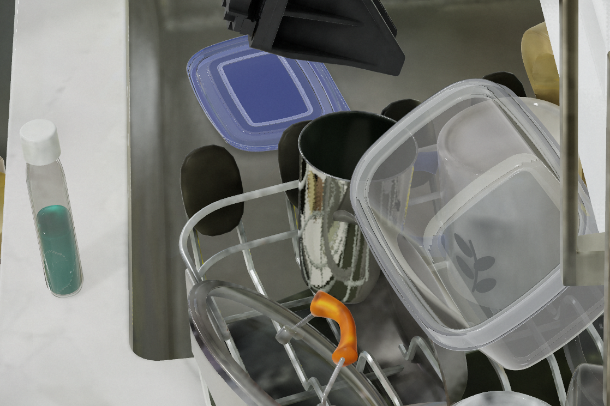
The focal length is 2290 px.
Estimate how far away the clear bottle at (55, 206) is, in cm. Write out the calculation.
Actual size ≈ 2.4 cm
Edges: (32, 211), (70, 204)
Apparent size = √((70 - 32)² + (211 - 204)²) = 39 px
Depth = focal length · actual size / apparent size = 2290 · 2.4 / 39 = 140.9 cm
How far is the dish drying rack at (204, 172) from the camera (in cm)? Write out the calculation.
Actual size ≈ 6.9 cm
Edges: (184, 208), (295, 210)
Apparent size = √((295 - 184)² + (210 - 208)²) = 111 px
Depth = focal length · actual size / apparent size = 2290 · 6.9 / 111 = 142.4 cm
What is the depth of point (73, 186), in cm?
155.7
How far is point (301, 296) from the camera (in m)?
1.429
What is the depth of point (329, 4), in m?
1.196
